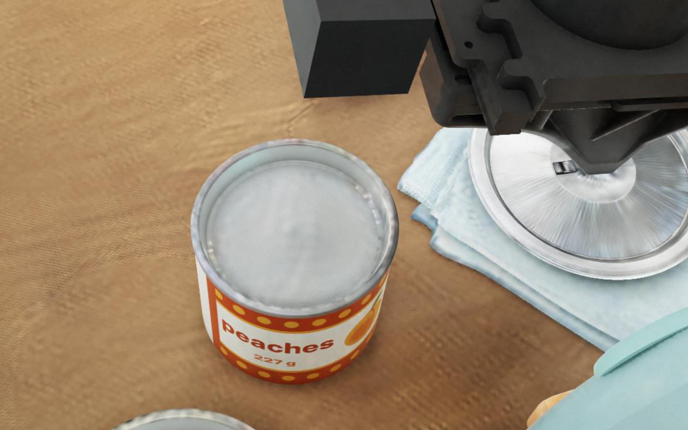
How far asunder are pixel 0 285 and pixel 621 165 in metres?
0.24

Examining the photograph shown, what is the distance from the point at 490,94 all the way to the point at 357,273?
0.08 m

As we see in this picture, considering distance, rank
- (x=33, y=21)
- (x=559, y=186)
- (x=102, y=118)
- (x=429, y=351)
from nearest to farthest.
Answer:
(x=429, y=351) → (x=559, y=186) → (x=102, y=118) → (x=33, y=21)

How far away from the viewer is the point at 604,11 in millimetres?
225

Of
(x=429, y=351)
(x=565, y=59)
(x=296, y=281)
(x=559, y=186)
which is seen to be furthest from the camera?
(x=559, y=186)

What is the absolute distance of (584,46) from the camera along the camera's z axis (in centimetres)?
23.2

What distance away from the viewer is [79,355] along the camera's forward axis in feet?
1.01

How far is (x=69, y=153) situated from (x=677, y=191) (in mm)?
245

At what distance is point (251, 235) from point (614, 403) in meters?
0.14

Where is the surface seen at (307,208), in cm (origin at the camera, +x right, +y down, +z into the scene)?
(-1.2, -0.2, 28.9)

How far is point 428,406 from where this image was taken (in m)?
0.31

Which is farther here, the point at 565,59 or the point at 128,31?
the point at 128,31

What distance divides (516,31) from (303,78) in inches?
2.64

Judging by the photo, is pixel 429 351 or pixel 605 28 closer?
pixel 605 28

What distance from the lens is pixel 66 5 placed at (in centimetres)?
39.9

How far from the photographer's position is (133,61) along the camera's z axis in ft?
1.26

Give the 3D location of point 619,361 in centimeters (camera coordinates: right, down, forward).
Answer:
(5.2, 2.8, 16.7)

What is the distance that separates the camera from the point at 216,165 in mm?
357

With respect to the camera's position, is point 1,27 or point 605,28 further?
point 1,27

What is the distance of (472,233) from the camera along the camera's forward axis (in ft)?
1.11

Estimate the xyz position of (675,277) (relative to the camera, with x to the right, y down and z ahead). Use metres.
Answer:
(0.127, 0.024, 0.336)

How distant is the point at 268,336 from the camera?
0.28 metres

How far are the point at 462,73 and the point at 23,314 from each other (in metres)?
0.18
